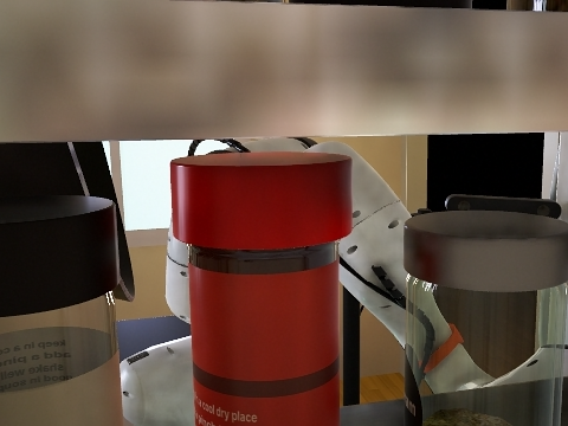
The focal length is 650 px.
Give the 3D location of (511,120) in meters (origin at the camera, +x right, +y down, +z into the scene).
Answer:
(0.048, -0.020, 0.134)

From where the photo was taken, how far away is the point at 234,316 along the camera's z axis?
0.152 meters

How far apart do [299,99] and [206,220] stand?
39 mm

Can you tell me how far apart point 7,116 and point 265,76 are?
0.046 meters

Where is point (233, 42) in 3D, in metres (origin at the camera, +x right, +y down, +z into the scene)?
(-0.009, -0.031, 0.119)

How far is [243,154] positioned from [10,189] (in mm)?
113

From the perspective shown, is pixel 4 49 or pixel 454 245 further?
pixel 454 245

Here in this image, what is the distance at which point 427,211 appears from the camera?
1286 mm

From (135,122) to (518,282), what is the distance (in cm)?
9.4

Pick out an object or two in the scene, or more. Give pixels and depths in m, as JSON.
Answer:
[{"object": "spice jar", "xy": [509, 269], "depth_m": 0.149}]

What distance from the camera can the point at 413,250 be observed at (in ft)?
0.539

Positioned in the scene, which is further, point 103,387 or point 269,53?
point 103,387

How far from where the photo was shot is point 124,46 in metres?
0.115

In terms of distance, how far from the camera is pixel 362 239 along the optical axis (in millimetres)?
673

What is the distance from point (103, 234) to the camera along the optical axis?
0.139m

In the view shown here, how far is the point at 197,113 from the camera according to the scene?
12.0 cm

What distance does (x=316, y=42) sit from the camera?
123 millimetres

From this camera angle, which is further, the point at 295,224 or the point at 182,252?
the point at 182,252
